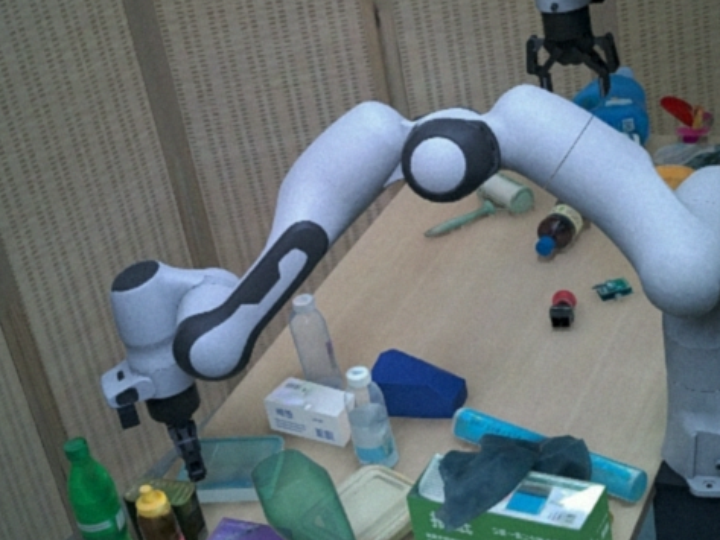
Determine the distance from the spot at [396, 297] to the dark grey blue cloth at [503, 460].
0.65 m.
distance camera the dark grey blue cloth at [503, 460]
1.77 m.
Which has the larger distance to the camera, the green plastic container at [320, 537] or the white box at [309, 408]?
The white box.
